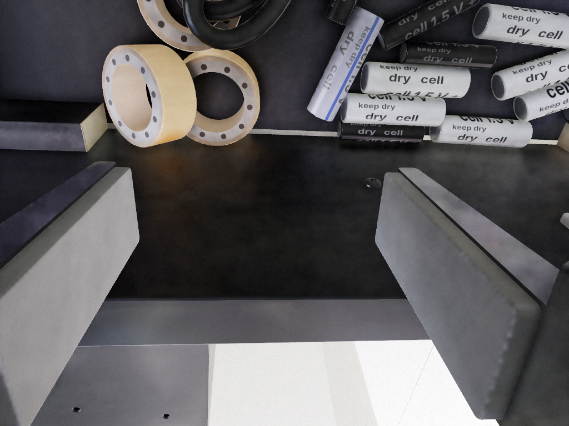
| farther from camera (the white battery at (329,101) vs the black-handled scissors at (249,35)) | the white battery |
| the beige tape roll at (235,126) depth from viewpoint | 18.2 centimetres |
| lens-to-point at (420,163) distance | 18.5 centimetres |
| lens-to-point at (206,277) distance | 10.8 centimetres |
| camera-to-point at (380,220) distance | 8.8 centimetres |
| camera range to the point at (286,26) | 17.7 centimetres |
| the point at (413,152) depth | 19.5 centimetres |
